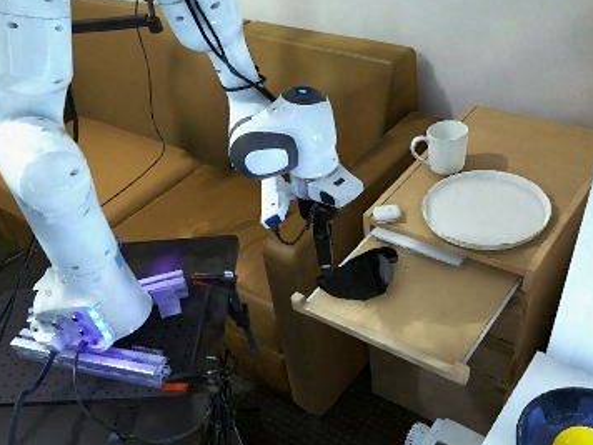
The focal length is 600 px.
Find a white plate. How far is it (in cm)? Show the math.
Location: (502, 219)
Endpoints: (423, 210), (551, 210)
Size in pixels = 551 - 423 = 128 px
True size ≈ 26.5 cm
Distance = focal length * true size / size in pixels = 600 * 26.5 / 128 = 124.2 cm
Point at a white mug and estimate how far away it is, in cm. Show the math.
Location: (440, 142)
Endpoints: (439, 121), (439, 174)
Size in pixels = 174 - 121 = 53 px
True size ≈ 12.4 cm
Distance = focal length * true size / size in pixels = 600 * 12.4 / 53 = 140.4 cm
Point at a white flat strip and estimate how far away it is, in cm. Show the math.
Location: (433, 252)
Endpoints: (371, 230), (461, 261)
Size in pixels = sqrt((461 - 371)^2 + (261 - 230)^2) = 95 px
True size ≈ 21.1 cm
Distance = focal length * true size / size in pixels = 600 * 21.1 / 95 = 133.3 cm
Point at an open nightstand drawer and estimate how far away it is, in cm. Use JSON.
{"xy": [445, 320], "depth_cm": 115.1}
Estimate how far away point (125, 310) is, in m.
1.05
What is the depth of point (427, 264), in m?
1.27
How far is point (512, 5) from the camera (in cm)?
144.3
